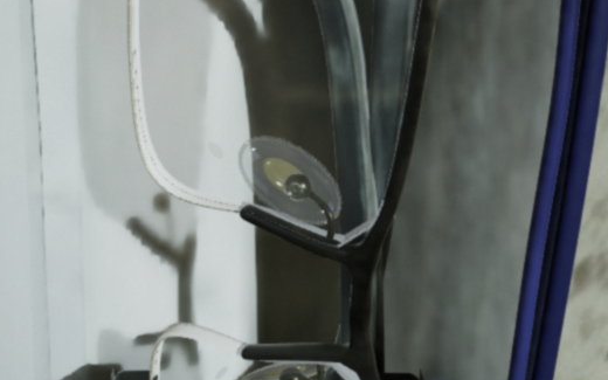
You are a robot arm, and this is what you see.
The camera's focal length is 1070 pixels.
Input: If I'm looking through this camera, how far away is the spot at <584, 190>?
Output: About 11.9 cm.
Input: If I'm looking through this camera, how far away is the spot at <595, 214>?
Output: About 21.6 cm.
Input: If I'm looking through this camera, how far away is the spot at <531, 102>?
Output: About 12.1 cm.
Input: If I'm looking through this camera, how far away is the spot at <512, 36>?
Output: About 12.4 cm.
Input: If I'm looking through this camera, how far away is the spot at <442, 310>?
Output: About 15.1 cm.
Input: If I'm looking through this camera, how far away is the spot at <23, 340>?
Output: About 15.3 cm.
Input: Guess how far the spot at <255, 329> is from the lens.
Output: About 17.4 cm.
